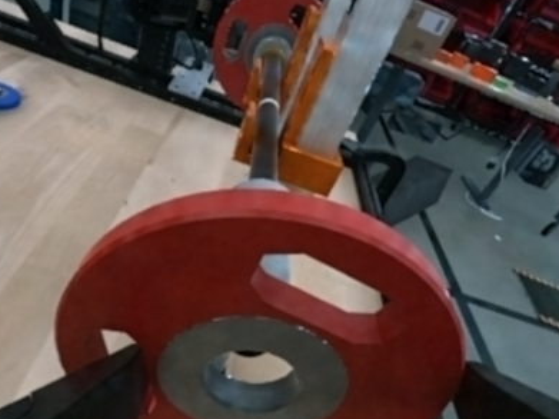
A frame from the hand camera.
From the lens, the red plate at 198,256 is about 7.9 cm away.
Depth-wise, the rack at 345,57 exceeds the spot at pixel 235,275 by 11.6 cm.
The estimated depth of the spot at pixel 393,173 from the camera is 77.8 cm.
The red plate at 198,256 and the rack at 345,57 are 14.3 cm apart.
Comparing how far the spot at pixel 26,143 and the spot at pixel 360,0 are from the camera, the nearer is the spot at pixel 360,0.
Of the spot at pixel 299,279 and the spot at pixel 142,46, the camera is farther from the spot at pixel 142,46.
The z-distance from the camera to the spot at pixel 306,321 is 8.8 cm.
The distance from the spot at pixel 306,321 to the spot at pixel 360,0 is 14.4 cm.
